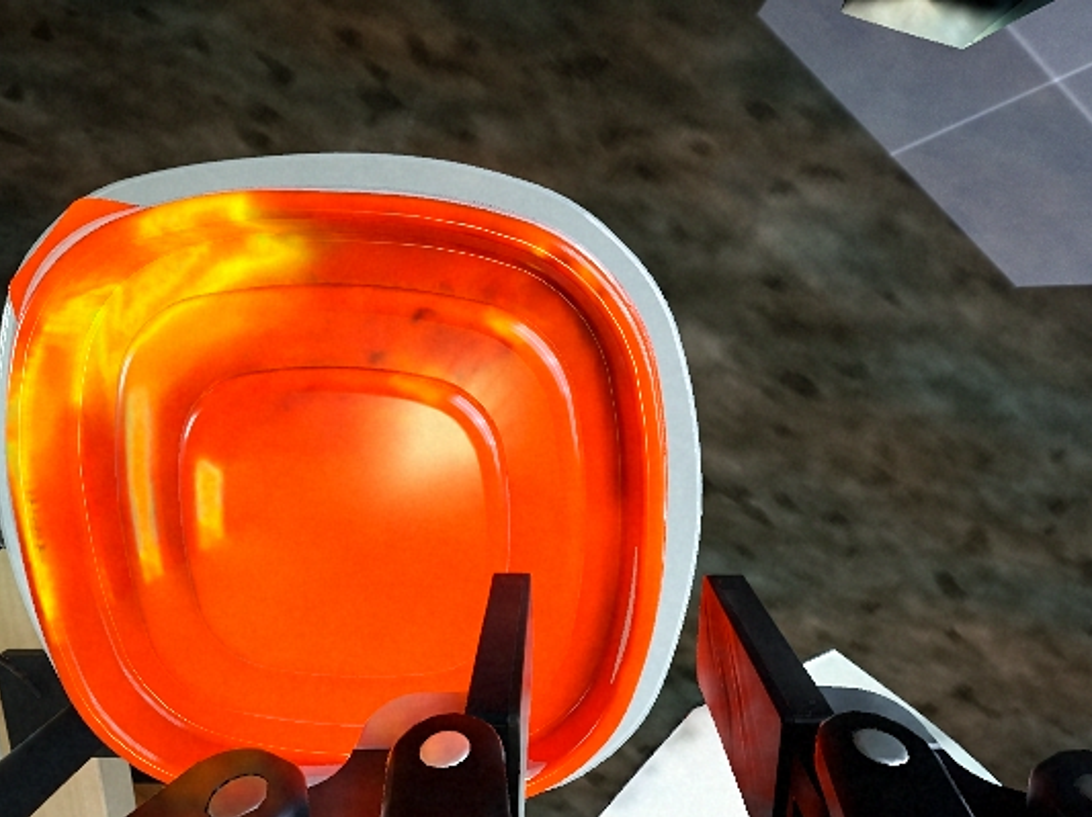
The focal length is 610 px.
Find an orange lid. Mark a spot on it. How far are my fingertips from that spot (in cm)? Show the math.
Where the fingertips would meet: at (616, 623), depth ≈ 10.9 cm
Orange lid: at (275, 381), depth ≈ 13.7 cm
Ahead = object depth - fingertip depth = 13.7 - 10.9 = 2.8 cm
Right of the fingertips ≈ -7.4 cm
Down from the fingertips ≈ -4.5 cm
Distance = √(ahead² + right² + down²) = √(2.8² + (-7.4)² + (-4.5)²) = 9.1 cm
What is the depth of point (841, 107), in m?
0.210
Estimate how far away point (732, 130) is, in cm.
21.2
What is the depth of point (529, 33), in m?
0.209
